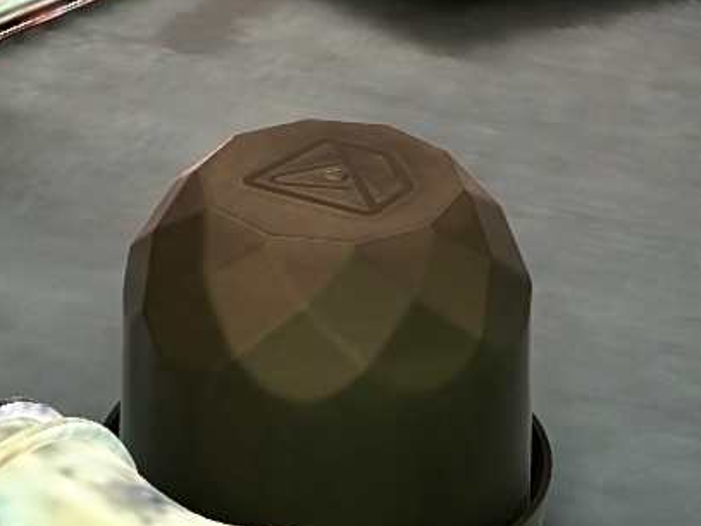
Q: distance from camera to the spot at pixel x=198, y=49?
A: About 66.8 centimetres.
Q: What's the distance to the spot at pixel x=424, y=273 from the camera position?
A: Roughly 43.5 centimetres.
Q: Let me check the distance from the spot at pixel x=235, y=7 to the spot at pixel x=198, y=49.
A: It comes to 2.8 centimetres.
